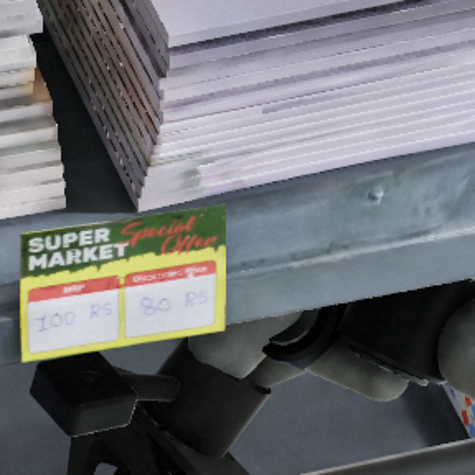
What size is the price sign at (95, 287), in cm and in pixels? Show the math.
Actual span ~ 10.0 cm
Opposite edges: (21, 298), (225, 268)
Apparent span = sqrt((225 - 21)**2 + (298 - 268)**2) = 206 px
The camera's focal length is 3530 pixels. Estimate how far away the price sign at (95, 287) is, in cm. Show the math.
Depth = focal length * actual span / apparent span = 3530 * 10.0 / 206 = 171.4 cm
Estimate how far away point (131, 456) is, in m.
1.902
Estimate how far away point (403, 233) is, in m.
1.700
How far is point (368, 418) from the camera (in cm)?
215.3
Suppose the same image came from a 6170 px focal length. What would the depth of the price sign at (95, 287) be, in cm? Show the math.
Depth = focal length * actual span / apparent span = 6170 * 10.0 / 206 = 299.5 cm
